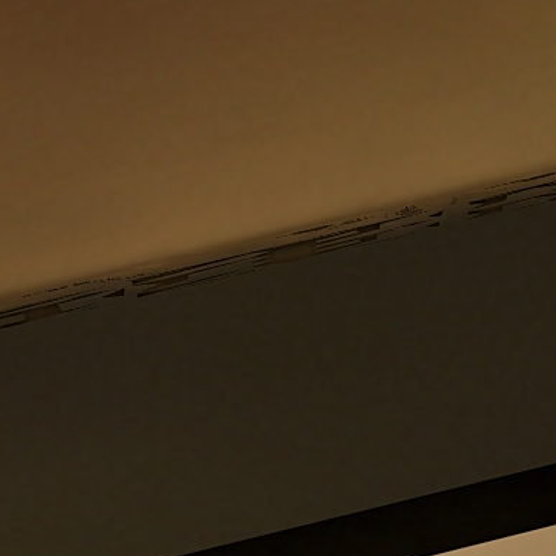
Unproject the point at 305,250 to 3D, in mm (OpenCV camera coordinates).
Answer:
(21, -21, 1469)

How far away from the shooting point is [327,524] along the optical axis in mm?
2297

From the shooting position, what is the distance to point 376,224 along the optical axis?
57.31 inches

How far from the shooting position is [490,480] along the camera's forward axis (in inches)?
91.12

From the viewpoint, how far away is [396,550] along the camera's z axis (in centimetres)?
228.5

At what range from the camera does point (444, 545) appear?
2.287 metres

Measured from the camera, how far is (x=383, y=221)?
4.769 ft

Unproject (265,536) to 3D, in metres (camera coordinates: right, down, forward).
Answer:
(-0.015, 0.306, 2.293)

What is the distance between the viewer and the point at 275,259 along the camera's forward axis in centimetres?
147.1

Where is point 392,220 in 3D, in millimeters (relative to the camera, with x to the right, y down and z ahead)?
(85, -43, 1455)

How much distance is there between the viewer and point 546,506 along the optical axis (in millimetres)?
2302

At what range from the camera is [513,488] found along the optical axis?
2.310 meters
